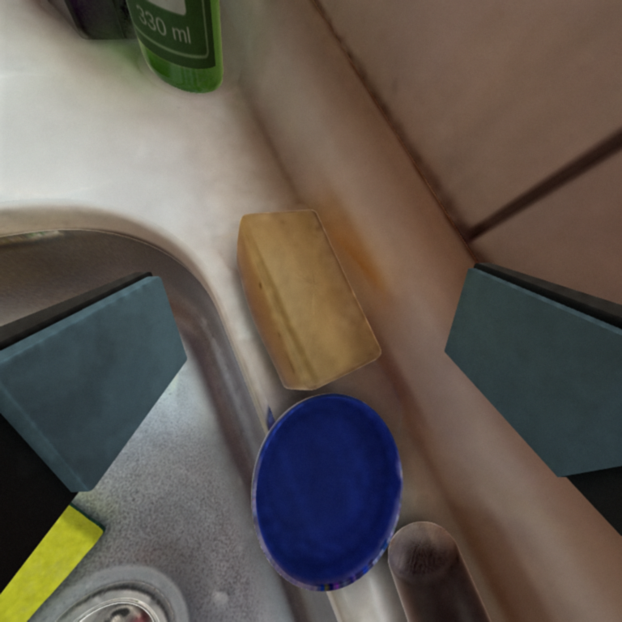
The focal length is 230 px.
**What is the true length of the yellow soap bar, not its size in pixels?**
9.1cm

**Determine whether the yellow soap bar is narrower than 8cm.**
yes

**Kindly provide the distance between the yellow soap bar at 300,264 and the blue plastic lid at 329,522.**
13.7cm

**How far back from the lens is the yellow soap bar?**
11.7cm

